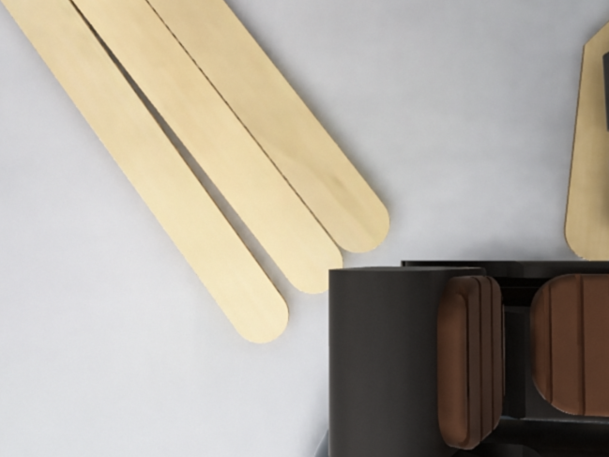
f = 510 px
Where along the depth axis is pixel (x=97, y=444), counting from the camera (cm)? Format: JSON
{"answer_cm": 16.5}
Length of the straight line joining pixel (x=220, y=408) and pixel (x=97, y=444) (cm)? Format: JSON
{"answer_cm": 4.4}
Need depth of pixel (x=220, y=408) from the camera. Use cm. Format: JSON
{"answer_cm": 15.9}
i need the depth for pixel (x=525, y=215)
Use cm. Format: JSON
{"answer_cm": 14.7}
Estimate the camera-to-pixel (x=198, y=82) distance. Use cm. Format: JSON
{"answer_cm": 15.2}
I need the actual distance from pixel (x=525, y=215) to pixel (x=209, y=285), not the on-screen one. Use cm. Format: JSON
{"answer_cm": 9.4}
